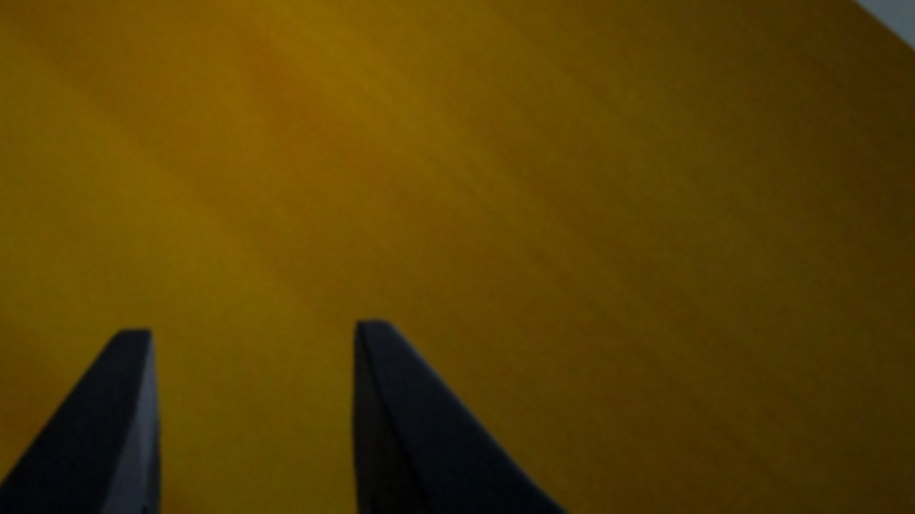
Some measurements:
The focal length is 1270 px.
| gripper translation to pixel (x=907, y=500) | right: 15.2 centimeters, then down: 15.1 centimeters, then forward: 11.8 centimeters |
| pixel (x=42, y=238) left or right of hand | left |
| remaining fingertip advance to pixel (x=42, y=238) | 16.4 centimeters |
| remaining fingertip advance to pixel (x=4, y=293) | 15.6 centimeters |
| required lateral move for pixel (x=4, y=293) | left |
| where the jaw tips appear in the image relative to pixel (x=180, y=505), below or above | above |
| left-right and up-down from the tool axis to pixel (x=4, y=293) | left: 5.7 centimeters, then down: 11.4 centimeters |
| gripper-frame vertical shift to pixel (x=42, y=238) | down: 10.4 centimeters |
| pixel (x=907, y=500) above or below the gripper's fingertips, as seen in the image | below |
